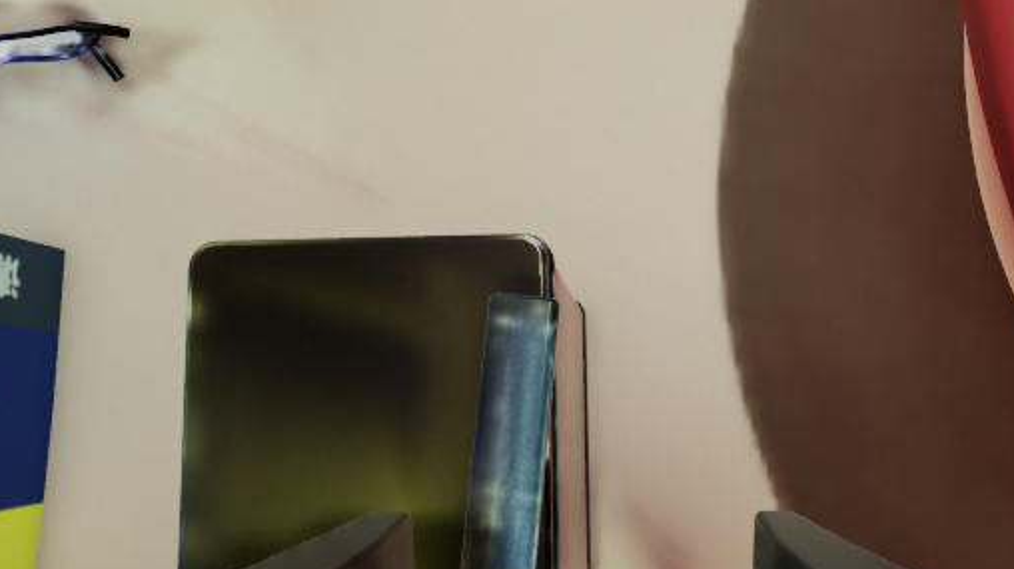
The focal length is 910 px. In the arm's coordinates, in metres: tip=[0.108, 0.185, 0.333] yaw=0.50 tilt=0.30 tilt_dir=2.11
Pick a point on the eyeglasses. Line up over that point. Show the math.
Eyeglasses: at (30, 48)
Spot straight below the gripper: (618, 436)
Gap right in the image ≈ -0.266 m
Gap up in the image ≈ 0.174 m
Image right, in the arm's axes = (cos(yaw), sin(yaw)) = (cos(0.50), sin(0.50)) = (0.878, 0.479)
Image up, in the arm's axes = (-sin(yaw), cos(yaw)) = (-0.479, 0.878)
Move = gap right · image right + gap up · image up = -0.266 · (0.878, 0.479) + 0.174 · (-0.479, 0.878) = (-0.317, 0.025) m
New position = tip + move = (0.108, 0.185) + (-0.317, 0.025) = (-0.209, 0.210) m
Distance to move = √((-0.317)² + 0.025²) = 0.318 m
Lined up already (within 0.02 m)? 0.318 ≥ 0.02, so no
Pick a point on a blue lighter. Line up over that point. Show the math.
Blue lighter: at (507, 546)
Spot straight below the gripper: (618, 436)
Gap right in the image ≈ -0.023 m
Gap up in the image ≈ -0.016 m
Image right, in the arm's axes = (cos(yaw), sin(yaw)) = (cos(0.50), sin(0.50)) = (0.878, 0.479)
Image up, in the arm's axes = (-sin(yaw), cos(yaw)) = (-0.479, 0.878)
Move = gap right · image right + gap up · image up = -0.023 · (0.878, 0.479) + (-0.016) · (-0.479, 0.878) = (-0.013, -0.025) m
New position = tip + move = (0.108, 0.185) + (-0.013, -0.025) = (0.095, 0.160) m
Distance to move = √((-0.013)² + (-0.025)²) = 0.028 m
Lined up already (within 0.02 m)? 0.028 ≥ 0.02, so no
